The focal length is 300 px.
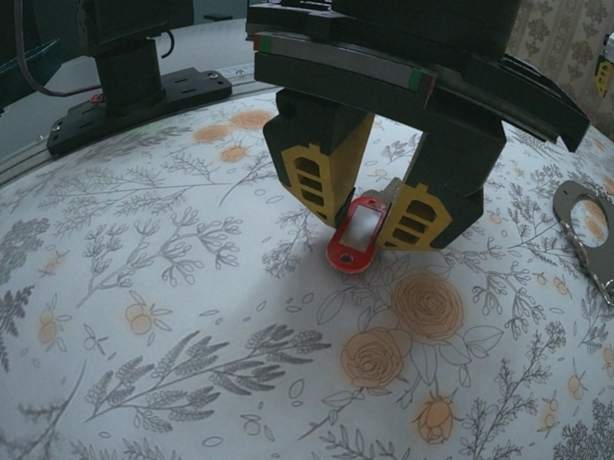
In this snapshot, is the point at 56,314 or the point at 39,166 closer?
the point at 56,314

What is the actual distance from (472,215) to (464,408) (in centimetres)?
8.5

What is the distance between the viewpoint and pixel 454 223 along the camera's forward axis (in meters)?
0.087

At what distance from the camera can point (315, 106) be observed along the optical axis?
80 mm

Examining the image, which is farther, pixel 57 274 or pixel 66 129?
pixel 66 129

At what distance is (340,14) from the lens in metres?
0.063

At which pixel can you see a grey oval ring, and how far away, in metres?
(593, 257), 0.154 metres

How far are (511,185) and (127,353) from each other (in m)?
0.288

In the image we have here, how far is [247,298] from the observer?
0.428ft

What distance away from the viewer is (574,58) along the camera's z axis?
1.479ft

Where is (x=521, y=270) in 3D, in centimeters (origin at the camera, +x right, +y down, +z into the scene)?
(13.4, 2.5, 15.0)

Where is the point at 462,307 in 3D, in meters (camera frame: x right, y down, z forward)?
(0.079, 0.039, 0.132)

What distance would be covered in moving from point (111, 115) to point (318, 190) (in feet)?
0.786

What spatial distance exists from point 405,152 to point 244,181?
0.420 feet

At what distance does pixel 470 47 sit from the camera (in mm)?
54

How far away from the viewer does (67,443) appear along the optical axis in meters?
0.072

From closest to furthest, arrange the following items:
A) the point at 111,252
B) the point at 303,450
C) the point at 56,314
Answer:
the point at 303,450 → the point at 56,314 → the point at 111,252

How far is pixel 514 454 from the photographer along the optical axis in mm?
80
